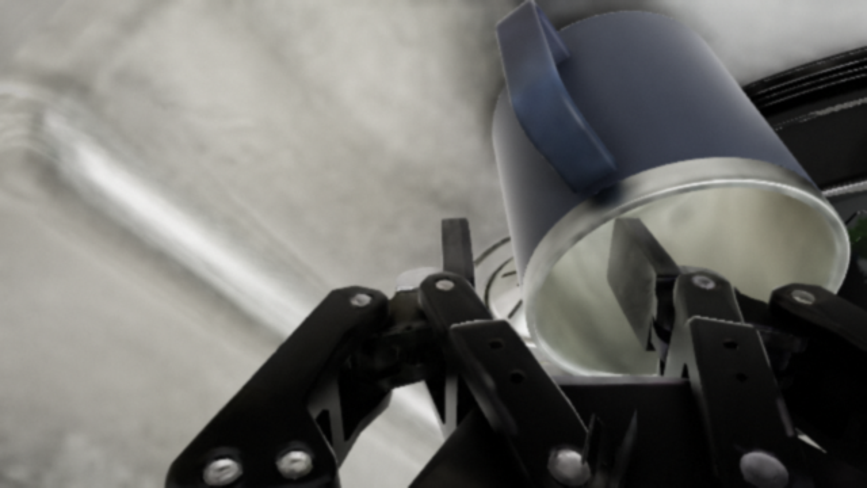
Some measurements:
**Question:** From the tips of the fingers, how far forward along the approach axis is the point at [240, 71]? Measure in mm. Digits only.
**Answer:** 73

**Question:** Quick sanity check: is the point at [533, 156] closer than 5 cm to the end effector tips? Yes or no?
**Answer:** yes

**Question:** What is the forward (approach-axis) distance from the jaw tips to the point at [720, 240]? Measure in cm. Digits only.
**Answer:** 3.5

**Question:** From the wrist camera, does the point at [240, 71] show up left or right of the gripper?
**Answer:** left

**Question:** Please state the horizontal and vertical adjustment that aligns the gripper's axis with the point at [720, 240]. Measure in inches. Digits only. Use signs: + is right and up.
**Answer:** [3.0, -0.6]

